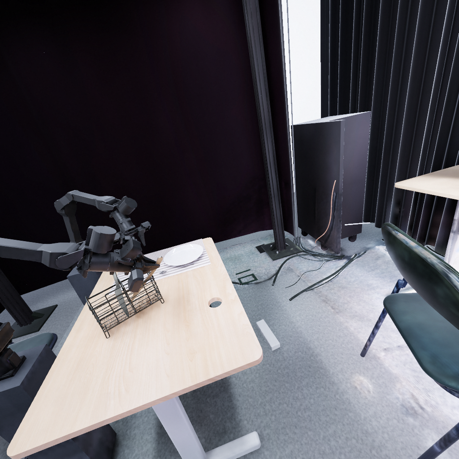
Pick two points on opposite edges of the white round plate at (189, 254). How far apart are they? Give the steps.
Real size ≈ 20.2 cm
Edges: (164, 261), (203, 248)
Apparent size = √((203 − 164)² + (261 − 248)²) = 41 px
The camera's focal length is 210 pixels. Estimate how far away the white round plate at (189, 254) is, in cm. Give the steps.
Distance from the camera = focal length × real size / apparent size = 210 × 20.2 / 41 = 103.5 cm
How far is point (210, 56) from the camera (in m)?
1.535
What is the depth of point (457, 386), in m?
0.547
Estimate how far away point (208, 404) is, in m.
1.000
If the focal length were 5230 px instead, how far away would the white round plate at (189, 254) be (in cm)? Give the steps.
Distance from the camera = focal length × real size / apparent size = 5230 × 20.2 / 41 = 2576.7 cm
